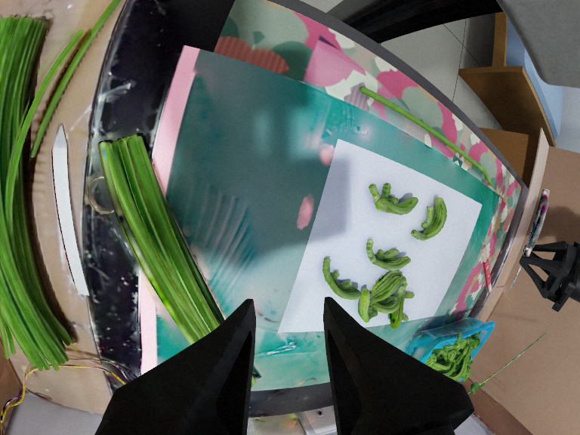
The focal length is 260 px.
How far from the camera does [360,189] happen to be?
0.790ft

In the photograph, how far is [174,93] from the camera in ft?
0.526

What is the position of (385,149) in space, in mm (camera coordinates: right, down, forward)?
(95, -68, 237)

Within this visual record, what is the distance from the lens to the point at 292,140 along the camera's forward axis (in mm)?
203

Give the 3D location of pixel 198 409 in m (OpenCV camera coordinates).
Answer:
(-0.019, 0.041, 0.041)

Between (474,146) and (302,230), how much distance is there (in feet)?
0.927

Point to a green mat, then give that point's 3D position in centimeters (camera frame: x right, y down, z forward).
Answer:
(254, 213), at (-3.0, -0.3, 21.2)

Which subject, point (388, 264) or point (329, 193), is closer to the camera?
point (329, 193)

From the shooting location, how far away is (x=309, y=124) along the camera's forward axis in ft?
0.668

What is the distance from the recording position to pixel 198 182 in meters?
0.189

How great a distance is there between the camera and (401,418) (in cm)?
3.3

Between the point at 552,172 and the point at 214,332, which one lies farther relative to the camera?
the point at 552,172

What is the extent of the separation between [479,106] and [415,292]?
167.6cm

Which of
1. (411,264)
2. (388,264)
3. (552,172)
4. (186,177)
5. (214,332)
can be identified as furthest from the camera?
(552,172)

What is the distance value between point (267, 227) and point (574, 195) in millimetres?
744

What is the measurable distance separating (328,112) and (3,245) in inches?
11.39

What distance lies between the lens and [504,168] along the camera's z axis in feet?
1.119

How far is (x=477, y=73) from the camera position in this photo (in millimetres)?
1013

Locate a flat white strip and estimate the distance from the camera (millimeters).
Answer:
[61,143], 133 millimeters
